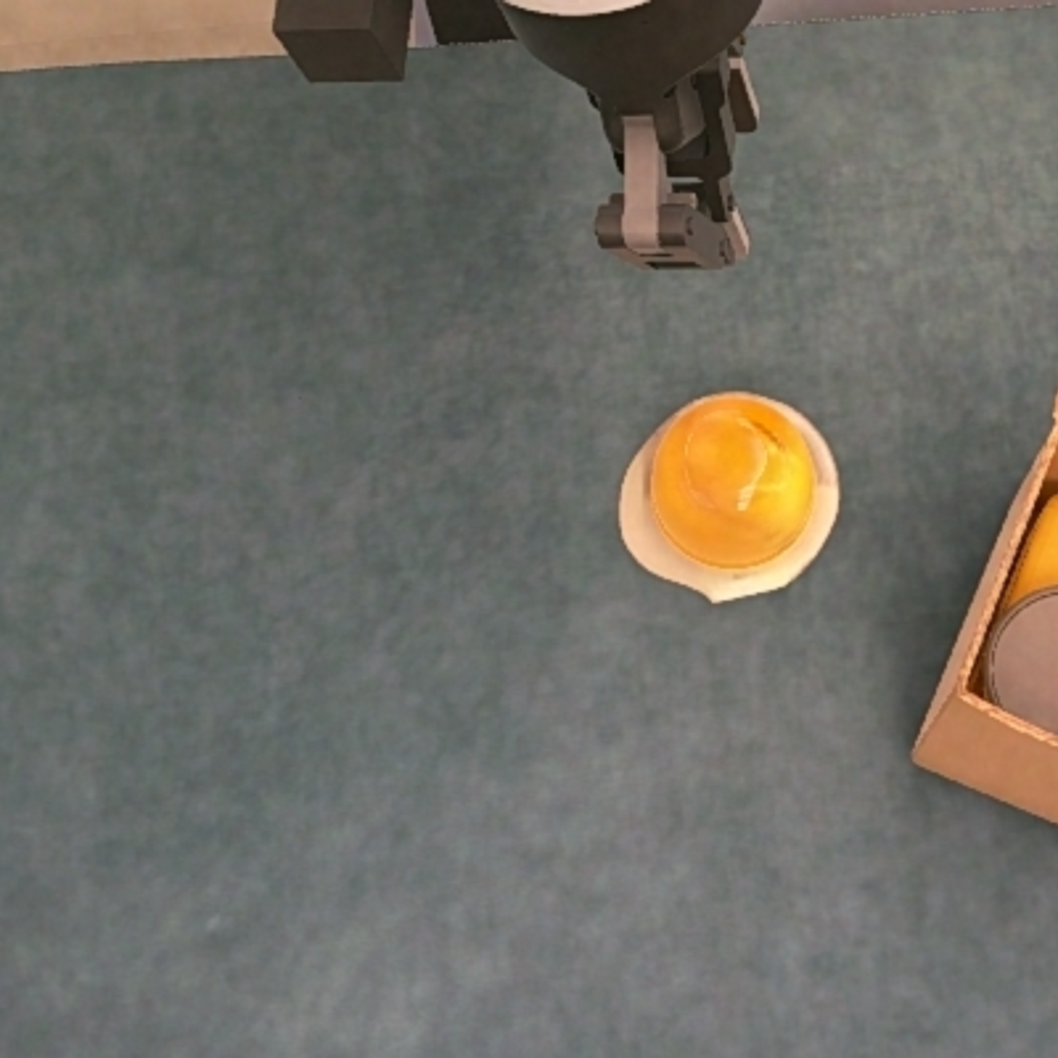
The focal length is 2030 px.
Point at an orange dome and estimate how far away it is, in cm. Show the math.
Pixel: (726, 503)
Edges: (640, 449), (824, 542)
Span in the image = sqrt((824 - 640)^2 + (542 - 449)^2) = 206 px
Actual span ≈ 9.3 cm
Depth = focal length * actual span / span in the image = 2030 * 9.3 / 206 = 91.6 cm
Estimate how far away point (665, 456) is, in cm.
86.7
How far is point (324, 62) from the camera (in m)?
0.510
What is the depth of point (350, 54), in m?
0.506
